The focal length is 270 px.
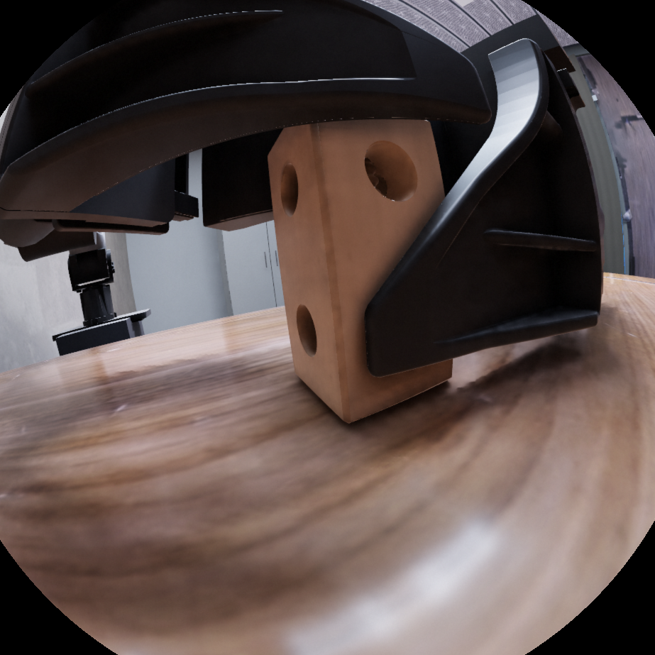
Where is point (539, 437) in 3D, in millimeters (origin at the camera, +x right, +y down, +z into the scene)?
(36, 19, 32)

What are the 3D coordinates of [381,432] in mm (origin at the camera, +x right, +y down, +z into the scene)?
(10, 19, 44)

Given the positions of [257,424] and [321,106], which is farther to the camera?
[257,424]

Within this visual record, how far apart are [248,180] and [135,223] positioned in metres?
0.041

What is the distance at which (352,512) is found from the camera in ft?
0.091

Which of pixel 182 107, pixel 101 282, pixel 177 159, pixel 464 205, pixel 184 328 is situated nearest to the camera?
pixel 182 107

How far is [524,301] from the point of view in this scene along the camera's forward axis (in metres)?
0.056

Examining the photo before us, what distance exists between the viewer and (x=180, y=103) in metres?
0.020

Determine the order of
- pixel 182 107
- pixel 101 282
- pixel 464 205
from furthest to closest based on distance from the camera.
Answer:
pixel 101 282, pixel 464 205, pixel 182 107

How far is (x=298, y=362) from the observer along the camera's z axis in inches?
2.60

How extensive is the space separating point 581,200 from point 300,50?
86mm

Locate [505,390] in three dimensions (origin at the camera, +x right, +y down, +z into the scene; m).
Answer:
(0.040, 0.014, 0.049)

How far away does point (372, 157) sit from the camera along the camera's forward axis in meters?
0.047

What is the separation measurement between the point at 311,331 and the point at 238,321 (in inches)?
4.88

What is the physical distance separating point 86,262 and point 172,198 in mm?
403

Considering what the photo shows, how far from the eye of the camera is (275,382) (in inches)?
2.76

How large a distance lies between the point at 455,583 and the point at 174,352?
12.8cm

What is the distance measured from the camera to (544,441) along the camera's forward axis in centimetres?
3.1

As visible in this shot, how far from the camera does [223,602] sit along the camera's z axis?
1.5 centimetres

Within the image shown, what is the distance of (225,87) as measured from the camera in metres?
0.021

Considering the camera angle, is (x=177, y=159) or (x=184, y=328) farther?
(x=184, y=328)
